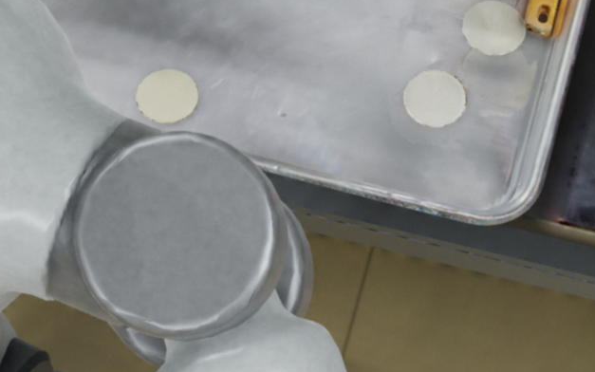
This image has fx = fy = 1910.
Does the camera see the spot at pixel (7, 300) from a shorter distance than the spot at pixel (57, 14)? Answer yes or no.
Yes
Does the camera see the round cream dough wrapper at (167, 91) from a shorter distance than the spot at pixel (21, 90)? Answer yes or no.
No
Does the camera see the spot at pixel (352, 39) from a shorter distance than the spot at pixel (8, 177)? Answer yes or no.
No
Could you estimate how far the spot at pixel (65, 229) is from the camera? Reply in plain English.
The spot at pixel (65, 229) appears at a camera distance of 90.3 centimeters.
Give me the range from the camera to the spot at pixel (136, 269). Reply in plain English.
In camera coordinates, the spot at pixel (136, 269) has a depth of 88.2 centimeters.
